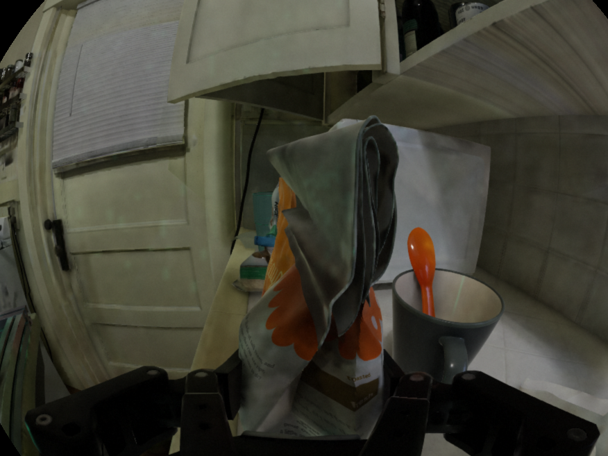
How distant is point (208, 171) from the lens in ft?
2.410

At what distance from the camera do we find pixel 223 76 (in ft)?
1.160

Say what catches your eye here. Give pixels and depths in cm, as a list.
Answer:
- food bag (303, 335): 7.9 cm
- orange spoon (417, 236): 22.6 cm

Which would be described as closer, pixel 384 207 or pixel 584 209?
pixel 384 207

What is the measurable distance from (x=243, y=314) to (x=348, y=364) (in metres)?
0.286

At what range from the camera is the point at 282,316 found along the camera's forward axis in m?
0.094

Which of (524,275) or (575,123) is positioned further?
(524,275)

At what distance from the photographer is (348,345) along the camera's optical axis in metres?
0.071

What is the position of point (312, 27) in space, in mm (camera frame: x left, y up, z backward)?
(-8, 303, -297)

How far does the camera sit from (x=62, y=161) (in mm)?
682

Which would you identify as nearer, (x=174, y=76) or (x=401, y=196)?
(x=401, y=196)

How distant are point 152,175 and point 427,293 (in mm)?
972

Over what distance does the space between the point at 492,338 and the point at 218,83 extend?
557 millimetres

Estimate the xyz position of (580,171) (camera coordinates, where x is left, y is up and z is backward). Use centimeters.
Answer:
(-44.0, 10.2, -22.0)

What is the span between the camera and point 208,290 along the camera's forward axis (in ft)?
3.146

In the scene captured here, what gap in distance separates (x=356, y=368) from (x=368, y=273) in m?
0.032

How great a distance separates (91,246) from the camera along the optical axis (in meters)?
0.830

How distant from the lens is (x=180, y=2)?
63.0cm
